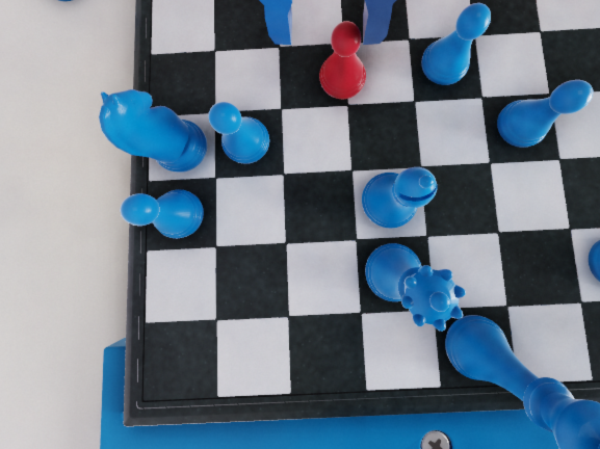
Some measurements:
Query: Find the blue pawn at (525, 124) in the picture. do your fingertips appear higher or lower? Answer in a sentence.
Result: In the picture, the fingertips appear higher than the blue pawn at (525, 124).
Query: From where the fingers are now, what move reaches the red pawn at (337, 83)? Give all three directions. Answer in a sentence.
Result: It's 0.010 m to the right, 0.008 m down and 0.013 m forward.
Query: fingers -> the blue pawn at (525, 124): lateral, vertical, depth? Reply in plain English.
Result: Looks like 0.064 m to the right, 0.022 m down and 0.011 m forward.
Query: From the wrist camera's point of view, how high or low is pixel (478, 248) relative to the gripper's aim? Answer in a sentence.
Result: Pixel (478, 248) is 0.058 m down.
